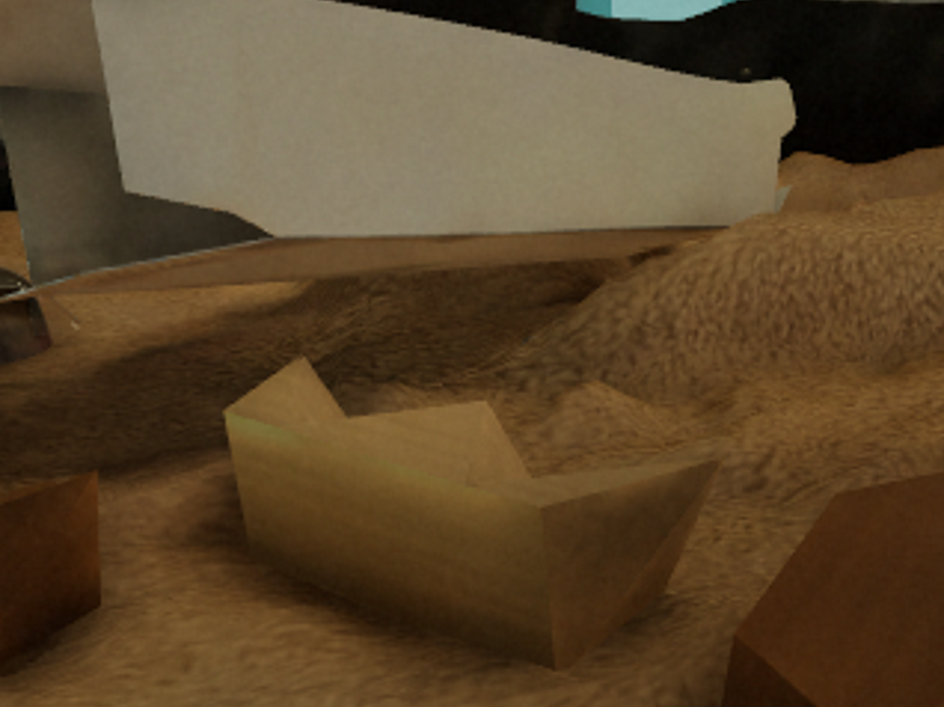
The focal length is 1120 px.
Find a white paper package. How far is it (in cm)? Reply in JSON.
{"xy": [250, 135], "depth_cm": 17.1}
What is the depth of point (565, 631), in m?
0.130
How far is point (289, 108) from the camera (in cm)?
17.6
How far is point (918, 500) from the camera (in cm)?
12.7
